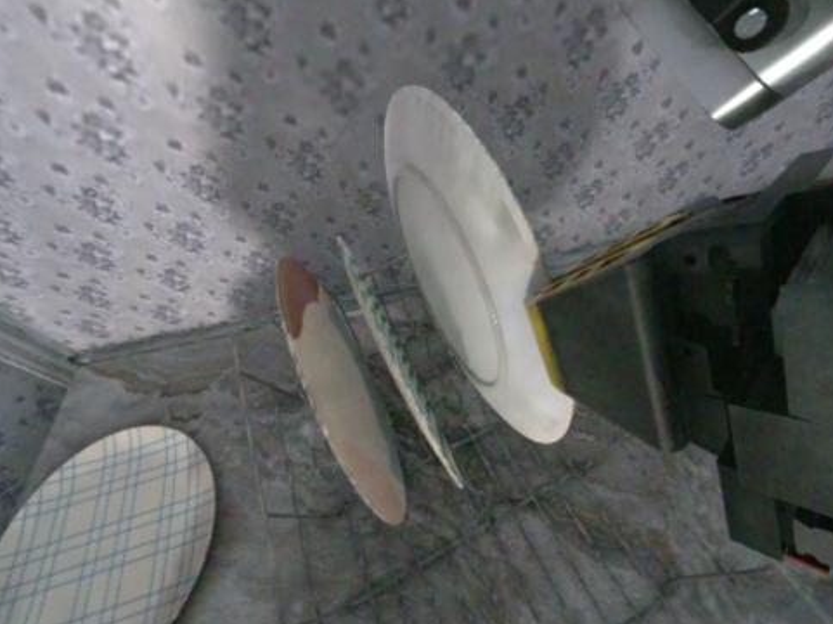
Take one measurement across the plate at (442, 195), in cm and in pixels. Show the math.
True size ~ 21.6 cm
Edge pixels: (401, 87), (553, 441)
Apparent size = sqrt((553 - 401)**2 + (441 - 87)**2) = 385 px
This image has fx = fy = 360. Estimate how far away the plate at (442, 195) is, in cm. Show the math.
Distance = focal length * true size / apparent size = 360 * 21.6 / 385 = 20.2 cm
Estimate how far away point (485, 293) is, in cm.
18.3
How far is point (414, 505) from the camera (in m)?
0.389
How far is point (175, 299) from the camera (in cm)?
52.2
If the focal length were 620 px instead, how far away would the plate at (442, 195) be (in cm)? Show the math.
Distance = focal length * true size / apparent size = 620 * 21.6 / 385 = 34.8 cm
